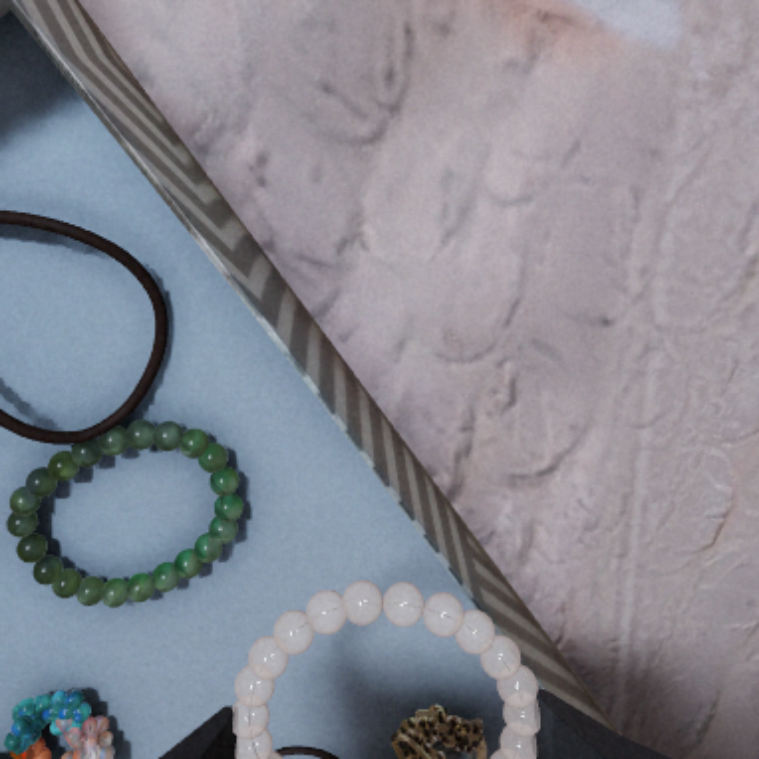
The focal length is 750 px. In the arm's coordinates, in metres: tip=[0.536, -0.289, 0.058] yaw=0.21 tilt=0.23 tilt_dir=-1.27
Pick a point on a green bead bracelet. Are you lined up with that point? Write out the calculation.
Green bead bracelet: at (18, 523)
Spot straight below the gripper: (373, 534)
Offset right in the picture ≈ -0.097 m
Offset up in the picture ≈ 0.011 m
Picture right, in the arm's axes = (cos(yaw), sin(yaw)) = (cos(0.21), sin(0.21)) = (0.978, 0.208)
Picture up, in the arm's axes = (-sin(yaw), cos(yaw)) = (-0.208, 0.978)
Move = offset right × picture right + offset up × picture up = -0.097 × (0.978, 0.208) + 0.011 × (-0.208, 0.978) = (-0.097, -0.009) m
New position = tip + move = (0.536, -0.289) + (-0.097, -0.009) = (0.439, -0.298) m
Distance to move = √((-0.097)² + (-0.009)²) = 0.097 m
Lined up (within 0.02 m)? 0.097 ≥ 0.02, so no
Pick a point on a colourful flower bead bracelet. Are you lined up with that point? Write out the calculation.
Colourful flower bead bracelet: at (30, 754)
Spot straight below the gripper: (373, 534)
Offset right in the picture ≈ -0.105 m
Offset up in the picture ≈ -0.073 m
Picture right, in the arm's axes = (cos(yaw), sin(yaw)) = (cos(0.21), sin(0.21)) = (0.978, 0.208)
Picture up, in the arm's axes = (-sin(yaw), cos(yaw)) = (-0.208, 0.978)
Move = offset right × picture right + offset up × picture up = -0.105 × (0.978, 0.208) + (-0.073) × (-0.208, 0.978) = (-0.088, -0.093) m
New position = tip + move = (0.536, -0.289) + (-0.088, -0.093) = (0.448, -0.382) m
Distance to move = √((-0.088)² + (-0.093)²) = 0.128 m
Lined up (within 0.02 m)? 0.128 ≥ 0.02, so no
